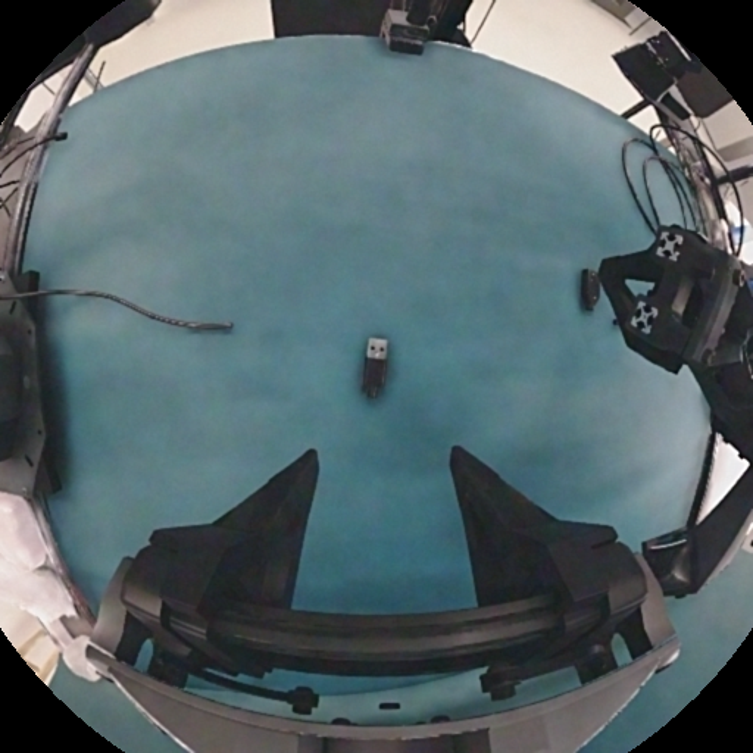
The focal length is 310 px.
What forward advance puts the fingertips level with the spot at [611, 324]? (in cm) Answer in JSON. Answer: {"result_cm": 12.4}
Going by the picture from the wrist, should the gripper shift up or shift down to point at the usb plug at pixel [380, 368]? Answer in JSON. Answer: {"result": "up"}
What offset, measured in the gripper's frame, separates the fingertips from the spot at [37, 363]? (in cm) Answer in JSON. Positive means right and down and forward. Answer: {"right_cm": -26.3, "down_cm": -4.4, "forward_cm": 2.3}
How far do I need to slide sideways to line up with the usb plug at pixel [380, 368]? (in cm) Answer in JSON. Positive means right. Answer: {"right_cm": -0.1}
